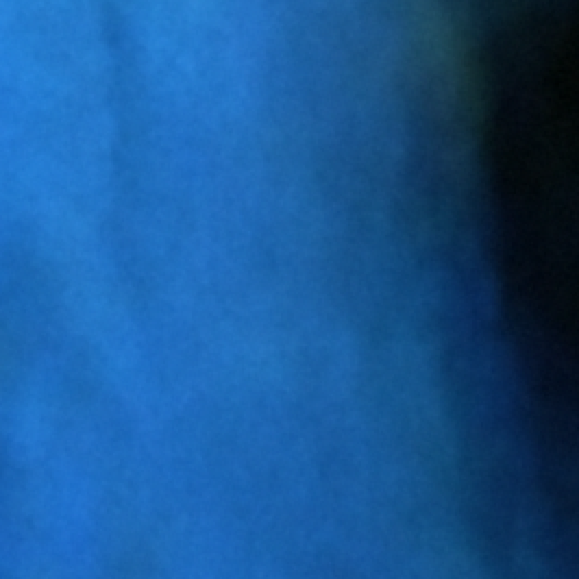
> Give me the range from the camera to the point at (175, 495).
approximately 27.9 cm
> does the point at (220, 85) exceed 20 cm in distance from the camera
Yes or no?
yes
> Taking depth into account, what's the distance between the point at (495, 447) and the point at (175, 495)?
approximately 8.2 cm
